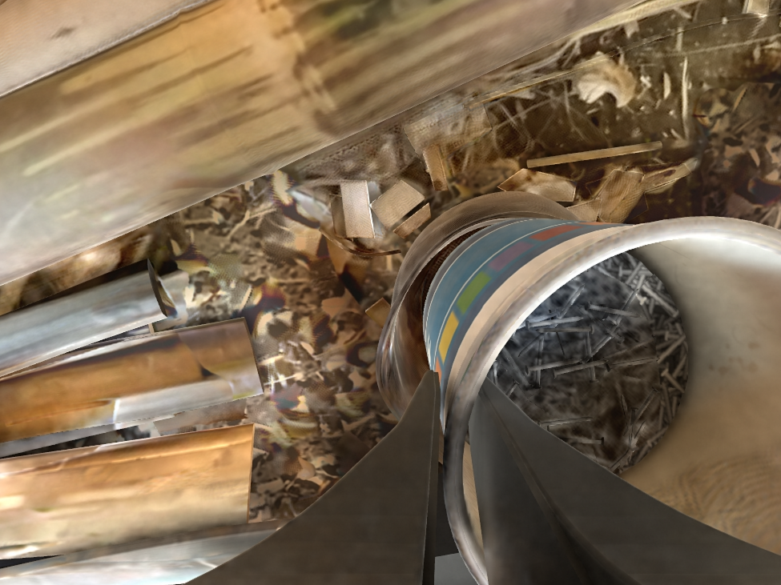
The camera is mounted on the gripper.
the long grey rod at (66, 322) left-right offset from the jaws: Left by 25.8cm
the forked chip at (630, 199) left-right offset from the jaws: Right by 15.1cm
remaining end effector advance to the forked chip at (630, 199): 24.0cm
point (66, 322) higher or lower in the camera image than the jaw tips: Higher
